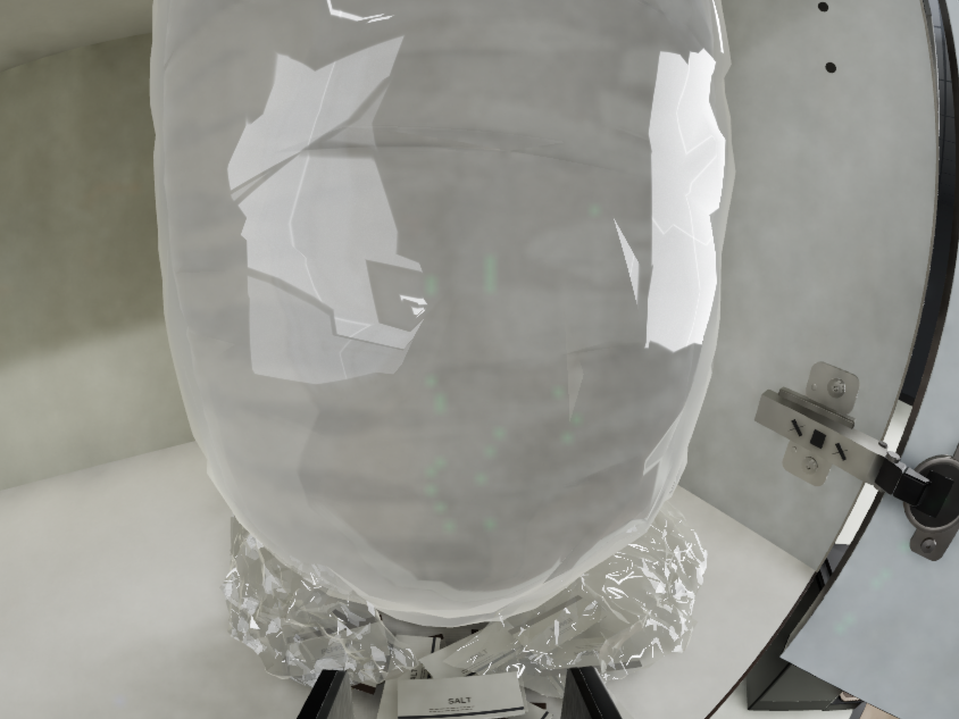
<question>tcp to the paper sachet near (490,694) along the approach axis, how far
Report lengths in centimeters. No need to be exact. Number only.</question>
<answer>3</answer>
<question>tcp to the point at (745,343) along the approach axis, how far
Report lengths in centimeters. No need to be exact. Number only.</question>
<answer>10</answer>
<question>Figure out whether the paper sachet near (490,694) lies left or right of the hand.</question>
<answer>right</answer>
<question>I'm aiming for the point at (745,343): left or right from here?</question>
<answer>right</answer>
